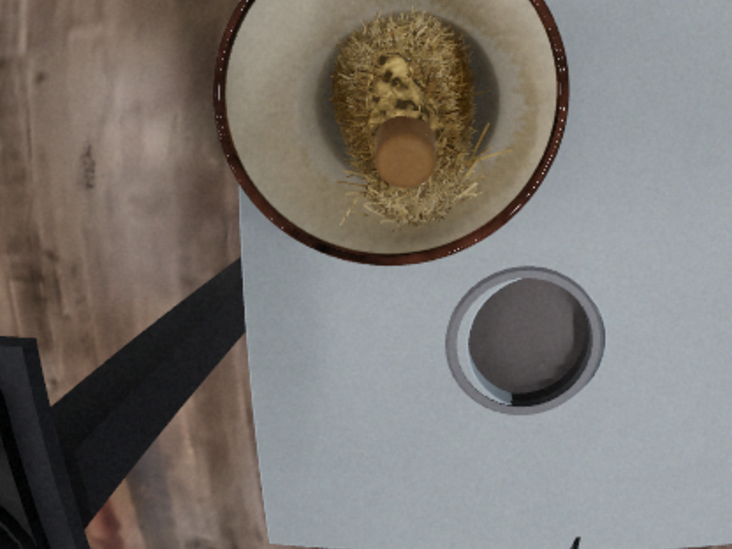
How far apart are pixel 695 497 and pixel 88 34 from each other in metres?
1.137

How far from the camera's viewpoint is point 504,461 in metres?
0.248

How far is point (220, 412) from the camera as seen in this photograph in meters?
1.140

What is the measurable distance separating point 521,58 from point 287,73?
6.7 cm

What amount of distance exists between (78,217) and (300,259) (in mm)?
994

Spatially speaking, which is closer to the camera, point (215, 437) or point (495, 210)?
point (495, 210)

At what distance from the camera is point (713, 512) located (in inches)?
9.58

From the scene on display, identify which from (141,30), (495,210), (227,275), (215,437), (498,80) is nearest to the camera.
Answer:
(495,210)

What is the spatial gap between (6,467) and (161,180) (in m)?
0.839

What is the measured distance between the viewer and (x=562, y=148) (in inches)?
8.39

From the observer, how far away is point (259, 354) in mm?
248

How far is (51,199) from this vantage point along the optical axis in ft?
3.514

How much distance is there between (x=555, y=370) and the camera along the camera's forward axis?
0.811 ft

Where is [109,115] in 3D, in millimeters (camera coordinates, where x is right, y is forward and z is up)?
(-467, 1017, 292)

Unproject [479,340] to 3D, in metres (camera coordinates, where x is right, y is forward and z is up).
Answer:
(0.047, 0.248, -0.027)

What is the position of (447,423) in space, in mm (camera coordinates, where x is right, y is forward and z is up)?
(34, 246, -62)

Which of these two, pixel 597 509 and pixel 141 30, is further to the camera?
pixel 141 30

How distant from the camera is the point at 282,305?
241 mm

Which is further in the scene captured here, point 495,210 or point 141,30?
point 141,30

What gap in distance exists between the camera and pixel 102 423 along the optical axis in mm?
361

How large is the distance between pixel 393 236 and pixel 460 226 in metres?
0.017

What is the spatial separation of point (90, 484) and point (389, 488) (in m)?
0.205

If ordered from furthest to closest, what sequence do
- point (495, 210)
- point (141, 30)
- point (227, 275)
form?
point (141, 30)
point (227, 275)
point (495, 210)
